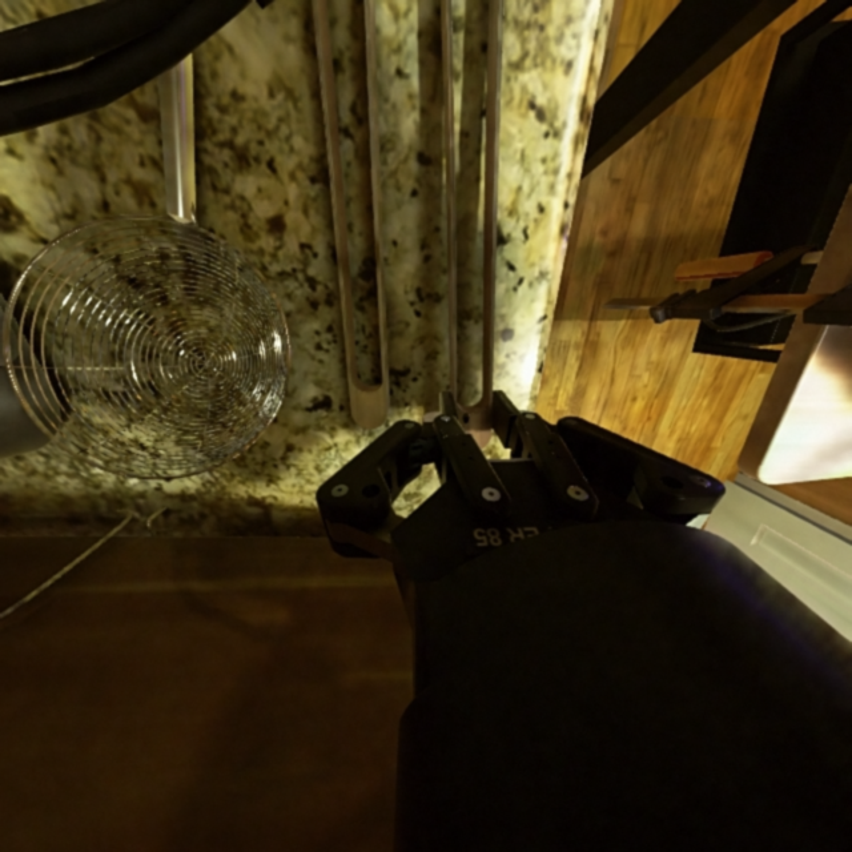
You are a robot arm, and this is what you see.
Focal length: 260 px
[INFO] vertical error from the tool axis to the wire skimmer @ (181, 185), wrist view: 4 in up.
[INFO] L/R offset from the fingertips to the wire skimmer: 6 in to the left.
